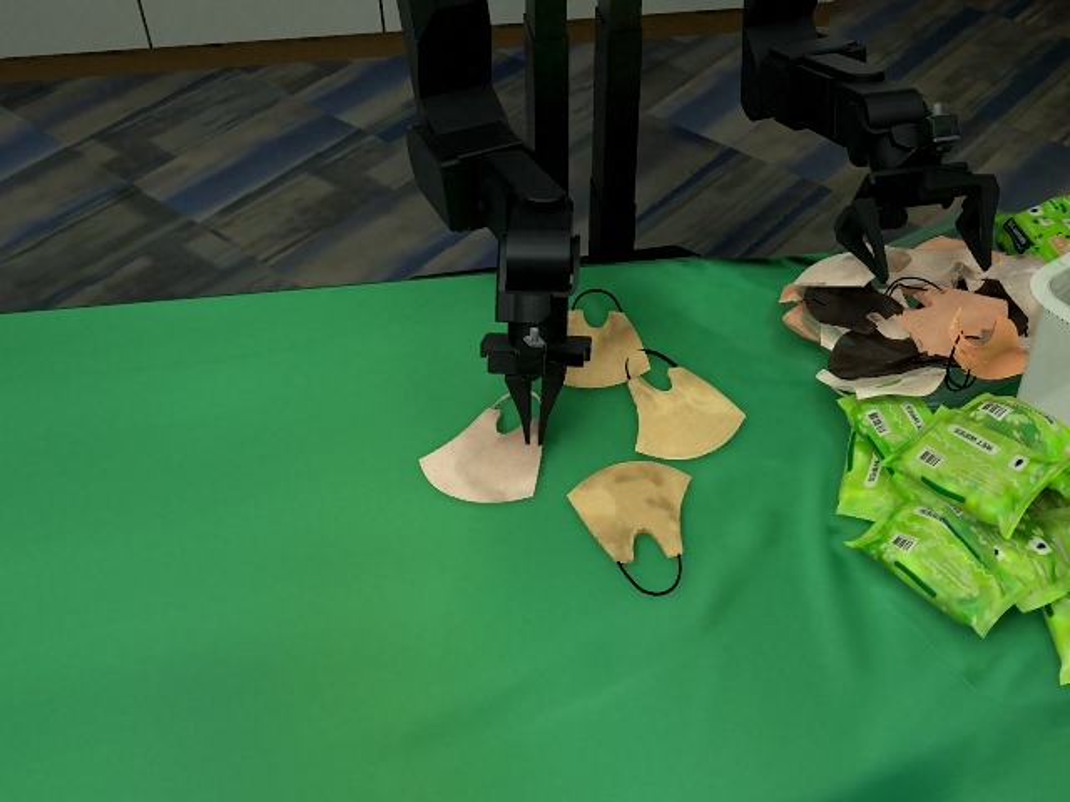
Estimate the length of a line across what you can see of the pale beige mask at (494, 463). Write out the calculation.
Physical size ≈ 10.4 cm
Edge pixels: (451, 496), (538, 431)
Size in pixels = √((538 − 451)² + (496 − 431)²) = 109 px
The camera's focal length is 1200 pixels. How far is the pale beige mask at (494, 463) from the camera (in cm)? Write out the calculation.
Distance from the camera = focal length × physical size ÷ size in pixels = 1200 × 10.4 ÷ 109 = 114.5 cm
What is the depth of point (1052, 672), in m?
0.974
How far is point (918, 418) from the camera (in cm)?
112.0
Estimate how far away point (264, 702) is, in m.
0.968
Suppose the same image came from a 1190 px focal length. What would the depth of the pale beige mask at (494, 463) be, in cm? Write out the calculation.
Distance from the camera = focal length × physical size ÷ size in pixels = 1190 × 10.4 ÷ 109 = 113.5 cm
